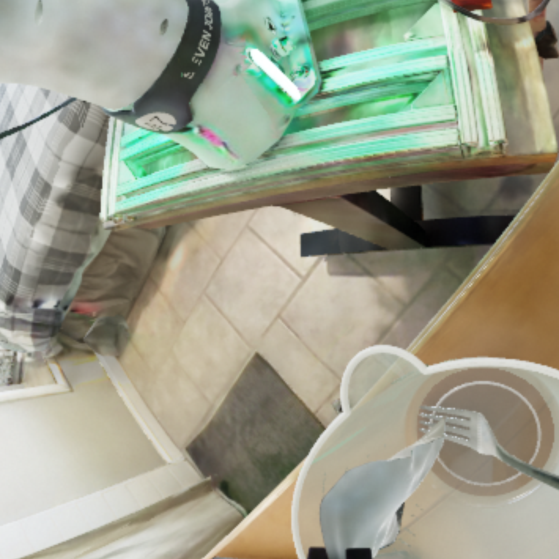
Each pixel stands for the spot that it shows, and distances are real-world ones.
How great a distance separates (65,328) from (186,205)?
1.343 meters

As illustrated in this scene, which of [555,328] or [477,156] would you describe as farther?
[477,156]

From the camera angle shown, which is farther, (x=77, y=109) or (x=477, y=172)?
(x=77, y=109)

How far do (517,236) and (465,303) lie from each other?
5.0 cm

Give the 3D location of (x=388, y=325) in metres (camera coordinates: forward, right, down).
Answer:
(1.132, 0.316, 0.133)

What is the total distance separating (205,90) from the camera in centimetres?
29.2

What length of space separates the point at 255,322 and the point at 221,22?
45.72 inches

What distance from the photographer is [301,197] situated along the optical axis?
0.484 meters

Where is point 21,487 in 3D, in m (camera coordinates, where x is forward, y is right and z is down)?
(1.029, -0.895, 0.663)

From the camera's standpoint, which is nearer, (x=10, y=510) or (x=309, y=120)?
(x=309, y=120)

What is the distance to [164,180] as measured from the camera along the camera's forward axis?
1.501 feet

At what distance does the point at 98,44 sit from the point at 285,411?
1250 millimetres

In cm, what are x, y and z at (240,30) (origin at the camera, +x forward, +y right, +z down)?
(29.2, -4.0, -20.8)

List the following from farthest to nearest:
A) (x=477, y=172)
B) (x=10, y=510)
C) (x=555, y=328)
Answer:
1. (x=10, y=510)
2. (x=477, y=172)
3. (x=555, y=328)

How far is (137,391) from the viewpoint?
1.740 m

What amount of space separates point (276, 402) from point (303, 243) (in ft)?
1.814

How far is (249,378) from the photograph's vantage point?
138.4 centimetres

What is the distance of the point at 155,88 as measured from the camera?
26.2 centimetres

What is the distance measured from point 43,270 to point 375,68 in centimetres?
122.7

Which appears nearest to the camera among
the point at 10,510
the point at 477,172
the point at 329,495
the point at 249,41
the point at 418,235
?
the point at 329,495

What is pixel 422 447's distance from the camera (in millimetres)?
121

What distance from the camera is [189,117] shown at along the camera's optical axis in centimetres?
30.5

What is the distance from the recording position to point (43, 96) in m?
1.096
